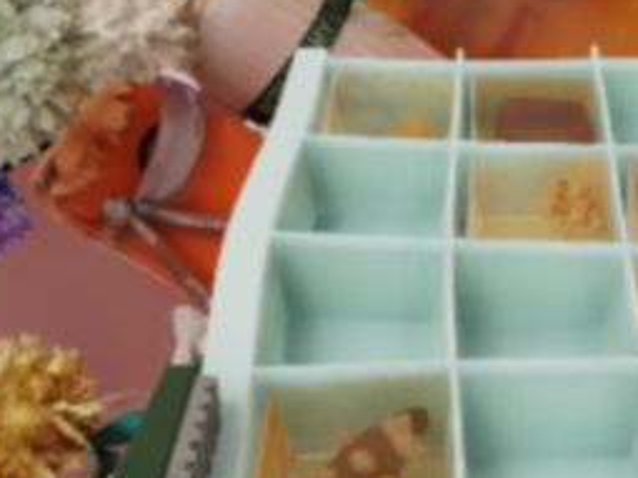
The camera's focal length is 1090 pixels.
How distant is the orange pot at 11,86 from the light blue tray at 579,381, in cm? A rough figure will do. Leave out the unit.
21
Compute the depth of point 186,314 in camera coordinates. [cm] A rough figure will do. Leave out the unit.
51
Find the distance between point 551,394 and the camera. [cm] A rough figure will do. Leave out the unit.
17
